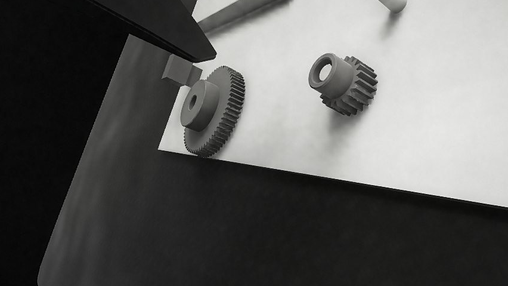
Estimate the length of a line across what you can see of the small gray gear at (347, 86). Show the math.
True span ≈ 2.6 cm
Edge pixels: (313, 63), (367, 99)
Apparent span = √((367 − 313)² + (99 − 63)²) = 65 px
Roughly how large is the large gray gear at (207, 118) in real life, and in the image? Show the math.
True span ≈ 6.1 cm
Edge pixels: (194, 153), (227, 66)
Apparent span = √((227 − 194)² + (153 − 66)²) = 93 px
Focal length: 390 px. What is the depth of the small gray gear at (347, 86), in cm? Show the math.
Distance from the camera = focal length × true span / apparent span = 390 × 2.6 / 65 = 15.6 cm
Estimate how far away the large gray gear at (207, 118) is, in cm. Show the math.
Distance from the camera = focal length × true span / apparent span = 390 × 6.1 / 93 = 25.6 cm
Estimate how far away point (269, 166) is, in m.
0.196
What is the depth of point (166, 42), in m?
0.136
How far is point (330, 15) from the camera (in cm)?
20.0
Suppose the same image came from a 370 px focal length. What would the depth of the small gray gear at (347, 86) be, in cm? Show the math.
Distance from the camera = focal length × true span / apparent span = 370 × 2.6 / 65 = 14.8 cm
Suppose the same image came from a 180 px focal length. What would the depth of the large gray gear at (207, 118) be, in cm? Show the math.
Distance from the camera = focal length × true span / apparent span = 180 × 6.1 / 93 = 11.8 cm
